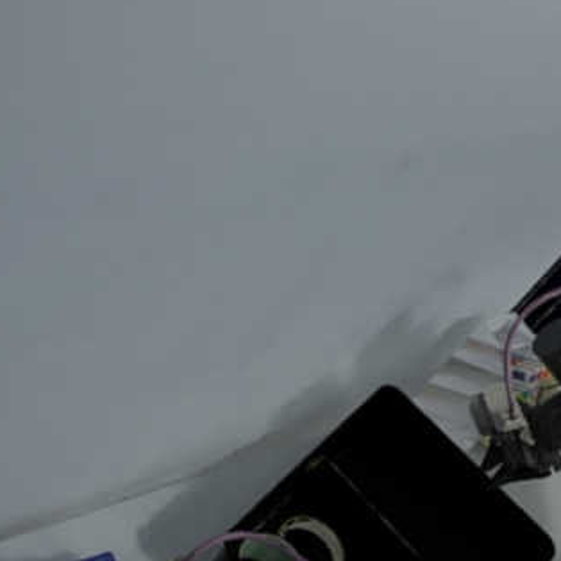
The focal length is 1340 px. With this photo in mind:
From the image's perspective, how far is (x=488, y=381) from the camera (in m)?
1.727

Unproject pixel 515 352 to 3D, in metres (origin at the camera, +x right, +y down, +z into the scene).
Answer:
(0.316, 0.097, 1.781)

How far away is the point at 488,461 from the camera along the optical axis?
5.073ft

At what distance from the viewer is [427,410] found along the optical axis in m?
1.805

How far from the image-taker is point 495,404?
1.422 m

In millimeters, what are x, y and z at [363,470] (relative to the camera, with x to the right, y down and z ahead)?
(106, 243, 1699)

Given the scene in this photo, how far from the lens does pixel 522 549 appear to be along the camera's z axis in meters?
1.676

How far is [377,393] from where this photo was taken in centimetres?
167.9

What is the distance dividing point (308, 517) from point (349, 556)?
0.068 meters

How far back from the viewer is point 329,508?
1581 mm

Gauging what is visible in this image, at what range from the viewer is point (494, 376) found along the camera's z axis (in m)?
1.719

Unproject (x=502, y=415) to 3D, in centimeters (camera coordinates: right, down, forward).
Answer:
(23.3, 14.1, 138.6)

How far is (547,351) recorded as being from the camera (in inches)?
55.68
